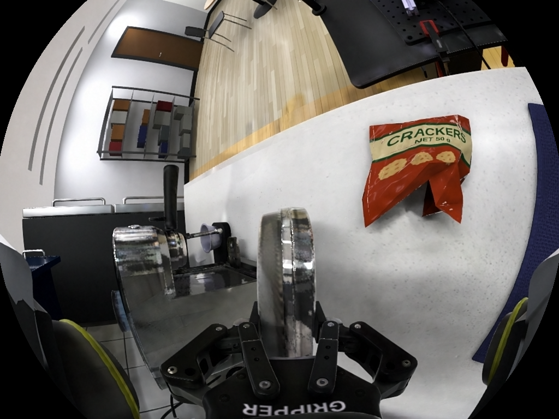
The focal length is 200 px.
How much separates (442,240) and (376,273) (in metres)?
0.104

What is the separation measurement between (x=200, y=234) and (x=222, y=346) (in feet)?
1.094

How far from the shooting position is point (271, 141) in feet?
1.304

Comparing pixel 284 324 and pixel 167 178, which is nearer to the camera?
pixel 284 324

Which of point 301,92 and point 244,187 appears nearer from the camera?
point 244,187

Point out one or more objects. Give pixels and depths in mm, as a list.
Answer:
- drip tray (285, 267): 133 mm
- red chip bag (447, 154): 126 mm

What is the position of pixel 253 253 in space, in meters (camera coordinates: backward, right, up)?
(-0.459, -0.063, -0.105)

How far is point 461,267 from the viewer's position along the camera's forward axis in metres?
0.156

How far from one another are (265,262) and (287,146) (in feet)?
0.903

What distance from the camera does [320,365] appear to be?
0.242 feet

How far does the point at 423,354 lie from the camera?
0.174 m

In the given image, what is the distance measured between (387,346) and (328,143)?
0.284 m

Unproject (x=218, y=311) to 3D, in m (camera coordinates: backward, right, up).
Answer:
(-0.284, -0.102, -0.170)

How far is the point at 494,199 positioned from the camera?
125 mm

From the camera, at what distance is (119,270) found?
0.191 metres

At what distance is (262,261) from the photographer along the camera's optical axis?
141mm

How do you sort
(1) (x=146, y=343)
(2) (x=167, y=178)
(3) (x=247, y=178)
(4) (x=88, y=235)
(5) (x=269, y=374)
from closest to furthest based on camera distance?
(5) (x=269, y=374) → (1) (x=146, y=343) → (2) (x=167, y=178) → (3) (x=247, y=178) → (4) (x=88, y=235)

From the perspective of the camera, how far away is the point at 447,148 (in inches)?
5.02
